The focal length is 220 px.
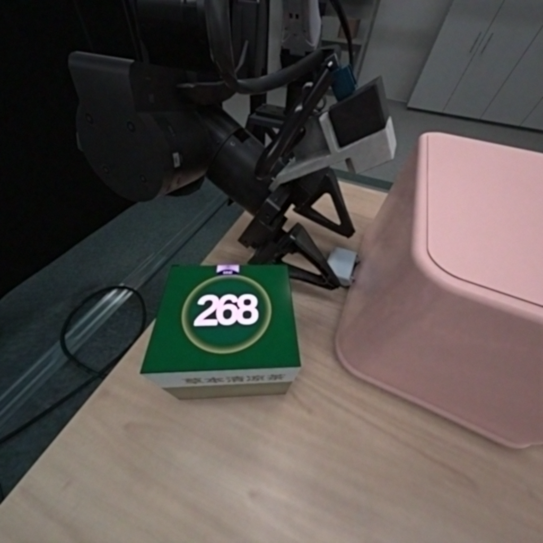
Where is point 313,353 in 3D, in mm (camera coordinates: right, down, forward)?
(37, 74, 199)

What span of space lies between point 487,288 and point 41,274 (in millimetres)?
1372

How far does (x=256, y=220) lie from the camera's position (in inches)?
7.21

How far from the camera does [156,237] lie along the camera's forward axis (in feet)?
3.706

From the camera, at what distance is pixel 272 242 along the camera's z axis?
177 millimetres

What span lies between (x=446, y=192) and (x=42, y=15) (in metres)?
1.275

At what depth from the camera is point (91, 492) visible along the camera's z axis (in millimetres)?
137

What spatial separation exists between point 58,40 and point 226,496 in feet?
4.324

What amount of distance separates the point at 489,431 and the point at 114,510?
25.4cm

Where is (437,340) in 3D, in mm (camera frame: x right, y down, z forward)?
(89, 37, 119)

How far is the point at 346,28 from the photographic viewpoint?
422 millimetres

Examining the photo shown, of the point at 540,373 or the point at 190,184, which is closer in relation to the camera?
the point at 540,373

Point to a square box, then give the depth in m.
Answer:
(206, 315), 0.134 m

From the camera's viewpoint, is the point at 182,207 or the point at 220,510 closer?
the point at 220,510

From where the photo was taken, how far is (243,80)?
0.396 feet

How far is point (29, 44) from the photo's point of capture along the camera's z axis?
709 millimetres

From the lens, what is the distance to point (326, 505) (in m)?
0.139

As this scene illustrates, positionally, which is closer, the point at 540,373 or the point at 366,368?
the point at 540,373
